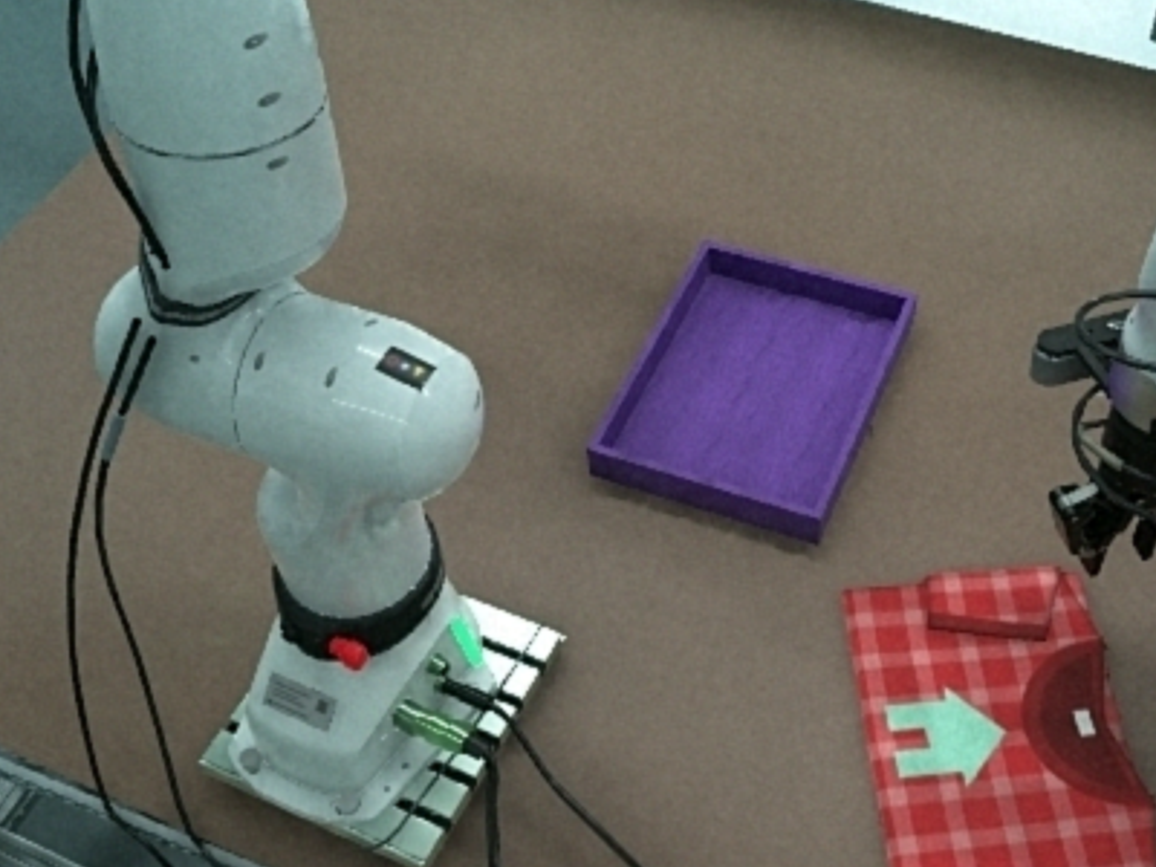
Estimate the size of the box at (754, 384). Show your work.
True size: about 22.4 cm
Endpoints: (641, 350), (872, 421)
Apparent size = sqrt((872 - 641)^2 + (421 - 350)^2) = 242 px
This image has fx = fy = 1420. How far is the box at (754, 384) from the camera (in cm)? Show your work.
Depth = focal length * true size / apparent size = 1420 * 22.4 / 242 = 131.4 cm
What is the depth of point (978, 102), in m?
1.576
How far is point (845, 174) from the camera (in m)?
1.517
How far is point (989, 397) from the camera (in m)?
1.332
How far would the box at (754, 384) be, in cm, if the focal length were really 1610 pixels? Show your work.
Depth = focal length * true size / apparent size = 1610 * 22.4 / 242 = 149.0 cm
